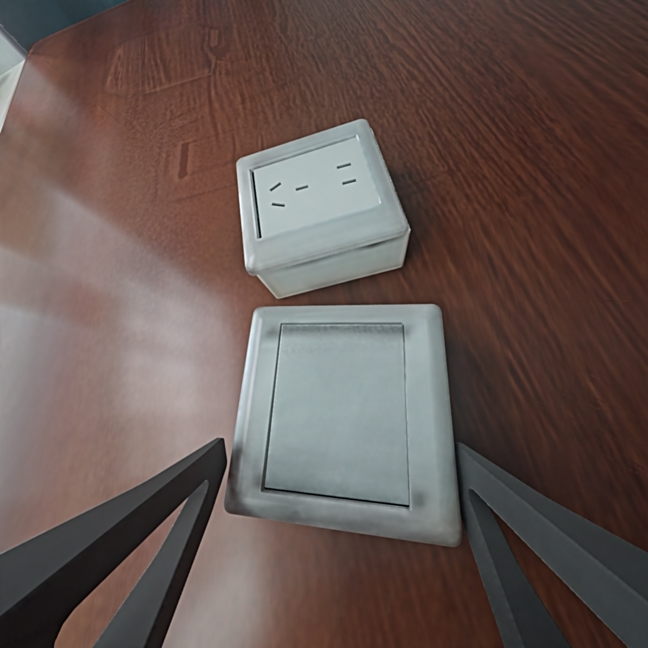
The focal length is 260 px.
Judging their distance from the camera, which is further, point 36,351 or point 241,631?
point 36,351

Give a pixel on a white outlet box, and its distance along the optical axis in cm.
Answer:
(322, 177), 14.5 cm

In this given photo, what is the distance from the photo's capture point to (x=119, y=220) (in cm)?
22.8

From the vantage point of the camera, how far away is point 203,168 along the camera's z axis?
23.1cm

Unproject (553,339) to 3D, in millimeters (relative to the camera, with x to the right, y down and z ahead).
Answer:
(120, 8, 134)

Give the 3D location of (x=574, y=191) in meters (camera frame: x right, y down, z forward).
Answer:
(0.155, -0.082, 0.159)

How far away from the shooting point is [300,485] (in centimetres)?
9.6

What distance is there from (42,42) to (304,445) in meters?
0.711

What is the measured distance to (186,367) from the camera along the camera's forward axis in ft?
0.551

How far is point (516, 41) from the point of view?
212mm

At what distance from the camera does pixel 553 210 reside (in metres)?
0.158

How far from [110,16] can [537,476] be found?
723mm

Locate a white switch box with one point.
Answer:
(338, 399)

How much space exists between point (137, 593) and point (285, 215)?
0.507ft

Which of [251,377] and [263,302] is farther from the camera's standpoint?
[263,302]

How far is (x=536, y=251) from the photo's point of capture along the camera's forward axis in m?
0.151

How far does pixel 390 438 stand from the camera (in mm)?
95

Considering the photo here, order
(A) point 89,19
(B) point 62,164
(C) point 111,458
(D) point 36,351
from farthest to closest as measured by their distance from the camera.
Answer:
(A) point 89,19
(B) point 62,164
(D) point 36,351
(C) point 111,458

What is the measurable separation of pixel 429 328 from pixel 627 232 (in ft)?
0.476
